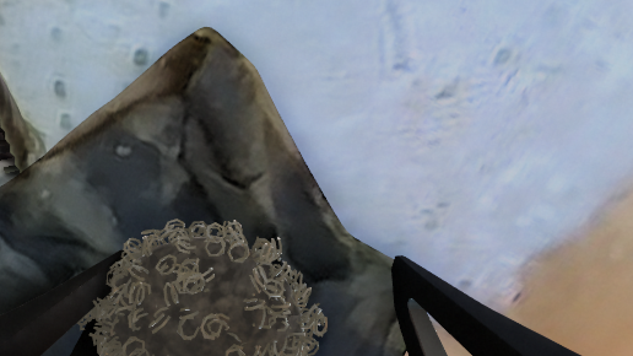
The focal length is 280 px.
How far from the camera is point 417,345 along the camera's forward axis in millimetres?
99

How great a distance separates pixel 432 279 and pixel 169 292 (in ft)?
0.256

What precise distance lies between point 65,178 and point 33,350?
0.067 metres

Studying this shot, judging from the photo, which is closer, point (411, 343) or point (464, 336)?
point (464, 336)

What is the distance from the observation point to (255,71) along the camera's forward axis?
0.313 feet

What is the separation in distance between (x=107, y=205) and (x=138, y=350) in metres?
0.055

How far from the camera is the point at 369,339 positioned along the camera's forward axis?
0.116 meters

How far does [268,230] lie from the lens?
101 millimetres

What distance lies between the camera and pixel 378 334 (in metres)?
0.116

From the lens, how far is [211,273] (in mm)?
76

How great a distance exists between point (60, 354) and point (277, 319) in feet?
0.257

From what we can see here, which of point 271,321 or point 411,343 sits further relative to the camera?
point 411,343

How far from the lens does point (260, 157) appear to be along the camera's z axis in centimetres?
9.8

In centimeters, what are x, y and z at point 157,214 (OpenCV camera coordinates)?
(-6.1, 1.4, 9.7)

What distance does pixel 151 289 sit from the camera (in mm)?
73

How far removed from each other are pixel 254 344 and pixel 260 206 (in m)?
0.042

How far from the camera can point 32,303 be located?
5.6cm

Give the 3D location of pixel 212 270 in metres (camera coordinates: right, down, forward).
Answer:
(-0.031, 0.026, 0.076)

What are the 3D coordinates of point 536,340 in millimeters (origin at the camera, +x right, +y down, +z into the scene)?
(44, 34, 71)

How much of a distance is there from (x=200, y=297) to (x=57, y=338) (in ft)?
0.117
